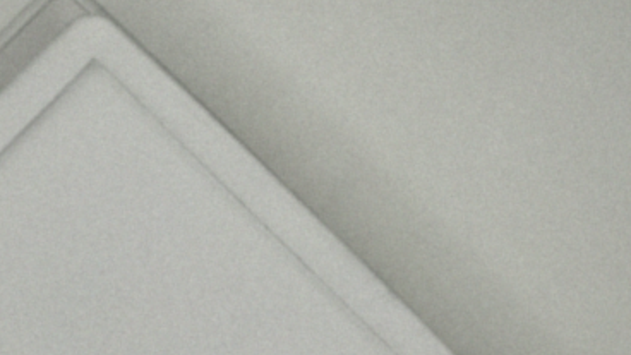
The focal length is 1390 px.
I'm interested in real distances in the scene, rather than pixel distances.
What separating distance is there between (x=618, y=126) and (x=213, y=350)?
30.7 cm

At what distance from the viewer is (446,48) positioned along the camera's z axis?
0.87 meters

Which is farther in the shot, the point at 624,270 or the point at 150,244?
the point at 624,270

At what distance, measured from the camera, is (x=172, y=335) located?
73.1cm

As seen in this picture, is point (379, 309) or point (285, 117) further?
point (285, 117)

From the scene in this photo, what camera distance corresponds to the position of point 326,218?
0.86 m

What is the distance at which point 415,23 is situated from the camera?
34.43 inches

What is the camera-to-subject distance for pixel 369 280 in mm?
731

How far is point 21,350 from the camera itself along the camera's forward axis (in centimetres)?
72.6

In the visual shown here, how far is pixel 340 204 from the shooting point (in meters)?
0.86

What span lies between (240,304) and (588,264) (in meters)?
0.25

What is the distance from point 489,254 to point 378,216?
72mm

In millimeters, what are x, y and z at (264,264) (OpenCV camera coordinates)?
(-27, 46, 736)

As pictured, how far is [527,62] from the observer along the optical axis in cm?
87.6

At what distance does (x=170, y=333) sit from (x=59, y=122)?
12.7 centimetres

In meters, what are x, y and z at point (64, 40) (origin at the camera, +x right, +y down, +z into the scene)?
(-0.134, -0.073, 0.738)

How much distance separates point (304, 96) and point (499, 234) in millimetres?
147

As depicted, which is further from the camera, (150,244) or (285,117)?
(285,117)

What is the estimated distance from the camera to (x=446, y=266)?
86.0 cm

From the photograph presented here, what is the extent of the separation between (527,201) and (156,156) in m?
0.25

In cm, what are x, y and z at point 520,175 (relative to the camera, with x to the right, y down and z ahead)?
(12.7, -0.1, 86.8)
